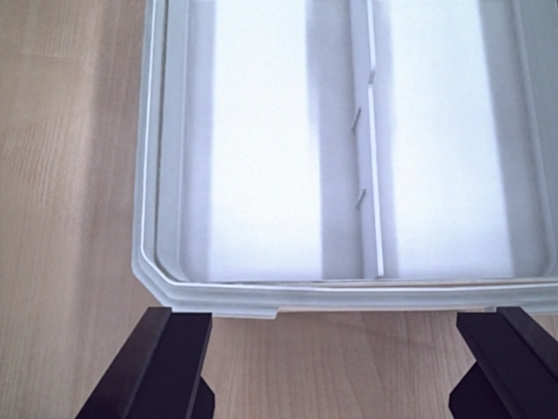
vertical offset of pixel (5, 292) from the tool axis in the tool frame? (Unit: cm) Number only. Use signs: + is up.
-7.7
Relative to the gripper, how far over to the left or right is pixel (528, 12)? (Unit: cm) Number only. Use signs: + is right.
+10.0
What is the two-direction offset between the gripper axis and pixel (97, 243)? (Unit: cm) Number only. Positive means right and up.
[-11.6, -5.3]
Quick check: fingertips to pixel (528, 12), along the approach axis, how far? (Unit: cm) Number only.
16.6
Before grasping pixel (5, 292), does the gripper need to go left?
yes
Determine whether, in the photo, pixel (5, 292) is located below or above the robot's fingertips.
above
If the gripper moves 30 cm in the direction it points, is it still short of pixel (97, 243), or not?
no
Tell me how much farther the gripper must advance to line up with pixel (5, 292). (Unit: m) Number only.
0.200
